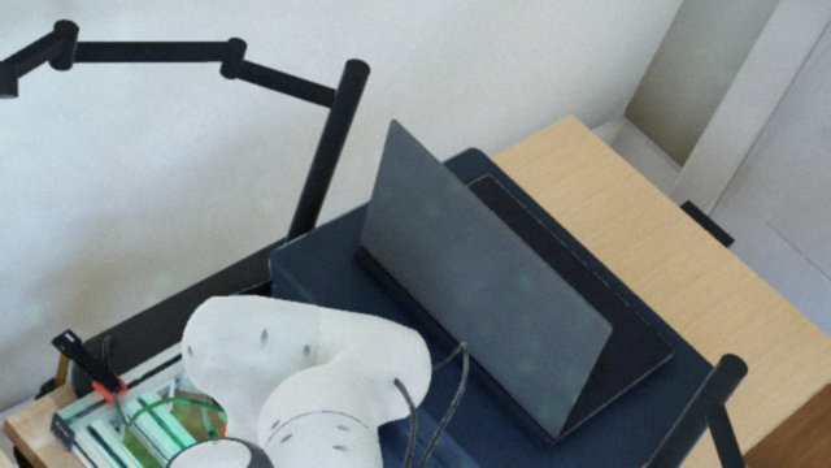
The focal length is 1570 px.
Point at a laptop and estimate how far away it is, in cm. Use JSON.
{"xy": [434, 251], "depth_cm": 184.4}
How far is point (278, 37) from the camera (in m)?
2.33
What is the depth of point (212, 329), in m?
1.54
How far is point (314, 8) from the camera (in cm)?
234.1
